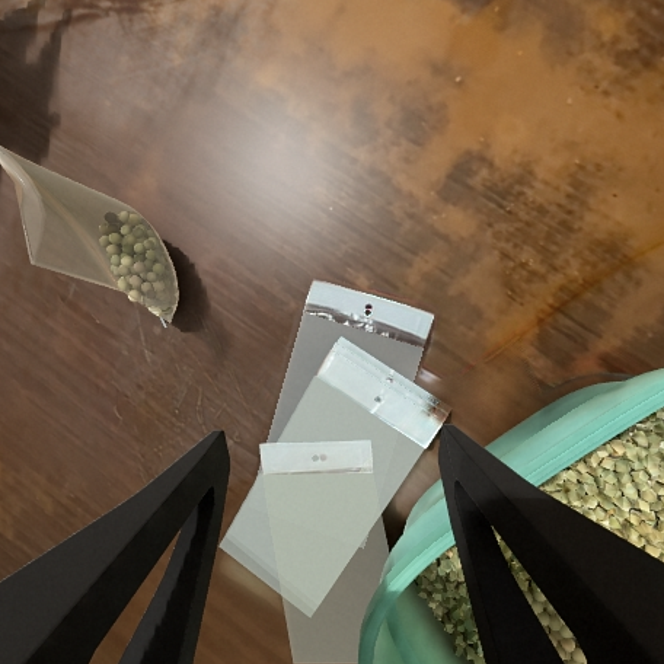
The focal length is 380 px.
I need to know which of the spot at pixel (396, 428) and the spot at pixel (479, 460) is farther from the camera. the spot at pixel (396, 428)
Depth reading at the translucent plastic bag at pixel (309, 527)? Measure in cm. around 27.4 cm
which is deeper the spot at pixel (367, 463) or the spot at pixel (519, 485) the spot at pixel (367, 463)
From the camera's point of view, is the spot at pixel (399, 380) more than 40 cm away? no
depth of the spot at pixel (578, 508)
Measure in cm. around 21.3 cm
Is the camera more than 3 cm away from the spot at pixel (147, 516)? yes
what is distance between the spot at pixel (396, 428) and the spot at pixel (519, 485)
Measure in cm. around 19.5 cm
